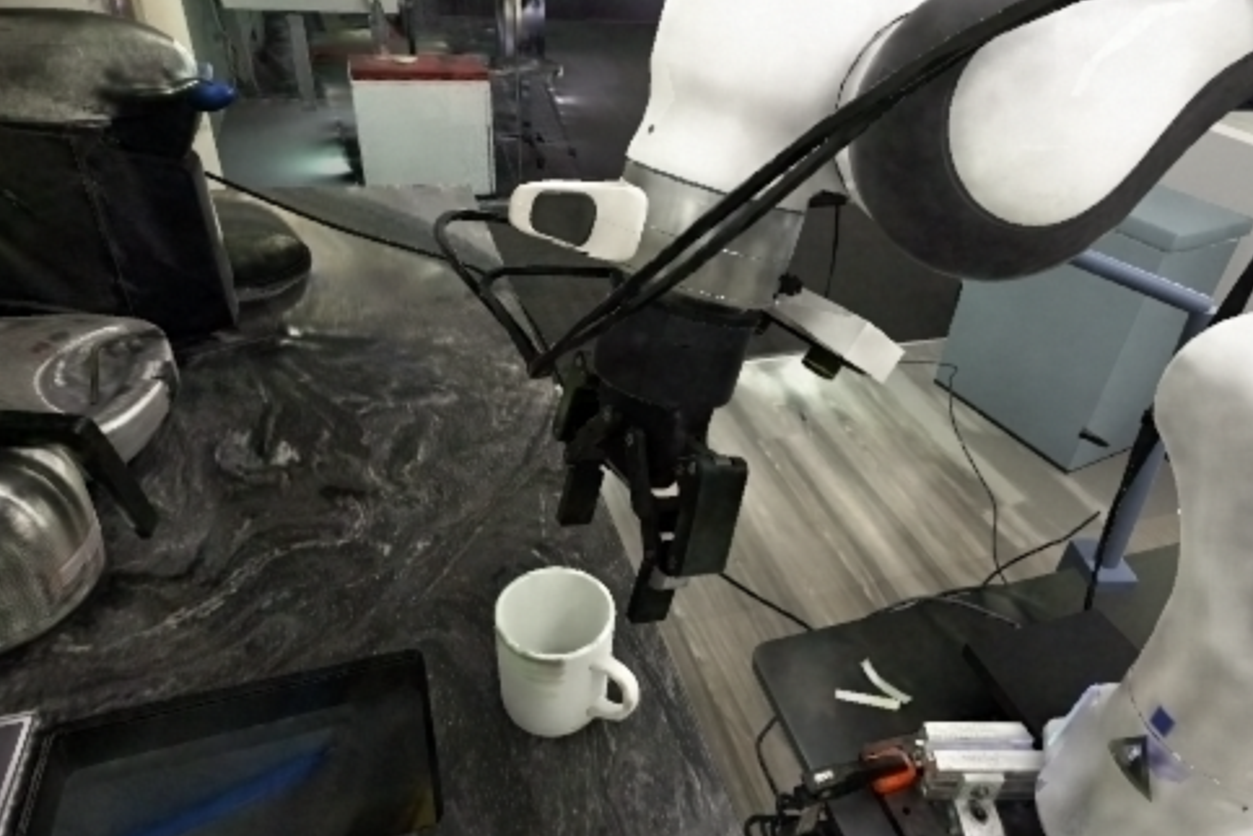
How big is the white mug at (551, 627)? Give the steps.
Actual size ≈ 11.3 cm
Edges: (535, 571), (580, 729)
Size in the image = sqrt((580 - 535)^2 + (729 - 571)^2) = 164 px
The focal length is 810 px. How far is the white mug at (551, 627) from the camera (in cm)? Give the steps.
Depth = focal length * actual size / size in the image = 810 * 11.3 / 164 = 55.8 cm
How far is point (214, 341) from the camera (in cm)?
91.8
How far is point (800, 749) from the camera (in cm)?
71.4
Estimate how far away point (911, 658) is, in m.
0.808
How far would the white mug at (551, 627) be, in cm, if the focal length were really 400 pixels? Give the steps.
Depth = focal length * actual size / size in the image = 400 * 11.3 / 164 = 27.6 cm
